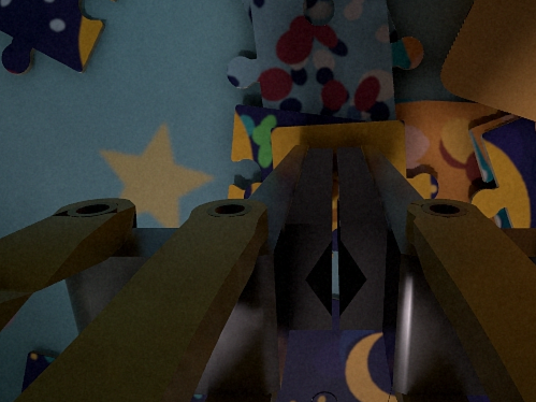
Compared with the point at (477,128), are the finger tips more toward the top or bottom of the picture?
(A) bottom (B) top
A

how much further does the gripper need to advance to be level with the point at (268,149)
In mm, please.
11mm

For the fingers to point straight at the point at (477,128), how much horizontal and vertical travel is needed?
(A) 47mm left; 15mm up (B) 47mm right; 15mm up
B

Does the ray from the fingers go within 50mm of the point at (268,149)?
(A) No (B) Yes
B

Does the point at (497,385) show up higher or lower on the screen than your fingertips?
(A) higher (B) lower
B

